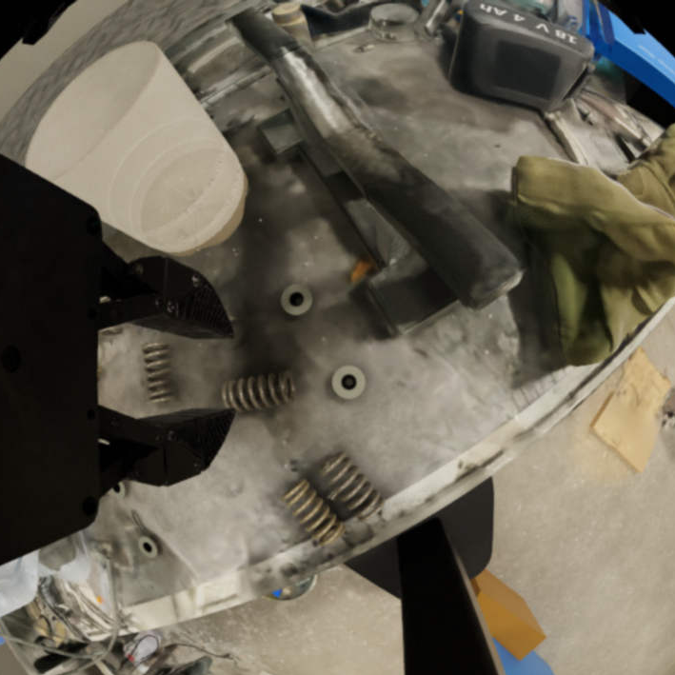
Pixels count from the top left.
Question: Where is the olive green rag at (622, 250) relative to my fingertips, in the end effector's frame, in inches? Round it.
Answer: Right 11 in, up 4 in and forward 1 in.

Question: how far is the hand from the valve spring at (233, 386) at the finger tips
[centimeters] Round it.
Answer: About 8 cm.

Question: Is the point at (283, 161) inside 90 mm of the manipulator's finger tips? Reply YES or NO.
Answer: NO.

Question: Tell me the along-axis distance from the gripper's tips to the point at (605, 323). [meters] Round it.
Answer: About 0.04 m.

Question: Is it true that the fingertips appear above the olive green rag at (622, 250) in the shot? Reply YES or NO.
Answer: NO.

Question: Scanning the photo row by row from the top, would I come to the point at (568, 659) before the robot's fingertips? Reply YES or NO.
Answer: NO.

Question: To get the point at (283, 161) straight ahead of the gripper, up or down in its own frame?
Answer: Up.

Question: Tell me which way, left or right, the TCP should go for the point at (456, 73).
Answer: Right.

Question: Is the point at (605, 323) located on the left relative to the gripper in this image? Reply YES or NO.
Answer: NO.

